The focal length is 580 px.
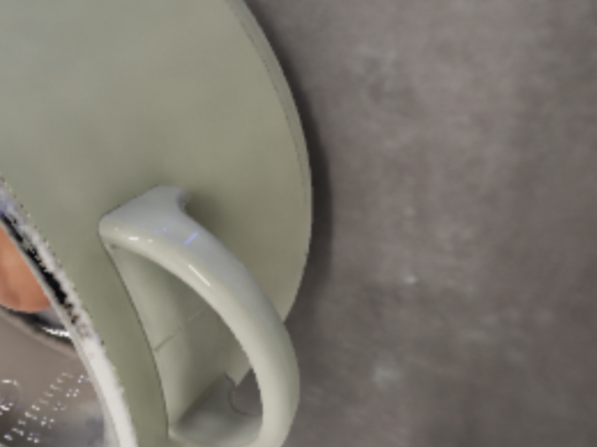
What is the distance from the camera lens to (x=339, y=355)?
28.9 centimetres

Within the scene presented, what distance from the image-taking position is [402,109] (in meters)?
0.21

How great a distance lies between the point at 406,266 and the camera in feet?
0.81

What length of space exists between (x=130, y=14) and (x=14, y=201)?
6.2 centimetres

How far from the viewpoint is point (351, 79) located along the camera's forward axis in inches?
8.37

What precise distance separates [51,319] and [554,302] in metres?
0.23

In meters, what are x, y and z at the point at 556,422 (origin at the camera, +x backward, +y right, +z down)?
(-0.261, 0.100, 0.080)

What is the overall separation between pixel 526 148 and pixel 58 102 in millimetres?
150

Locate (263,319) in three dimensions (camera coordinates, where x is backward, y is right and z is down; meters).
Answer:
(-0.117, -0.008, 0.019)

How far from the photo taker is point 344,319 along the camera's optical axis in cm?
27.5

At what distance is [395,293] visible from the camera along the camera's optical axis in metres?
0.26

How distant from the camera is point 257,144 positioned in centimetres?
17.1

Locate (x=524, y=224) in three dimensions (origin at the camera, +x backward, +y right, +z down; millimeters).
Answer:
(-219, 74, 0)

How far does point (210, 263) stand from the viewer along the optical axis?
0.375 feet

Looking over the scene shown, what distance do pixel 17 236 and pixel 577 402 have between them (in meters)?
0.23

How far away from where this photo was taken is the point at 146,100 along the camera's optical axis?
0.14 m
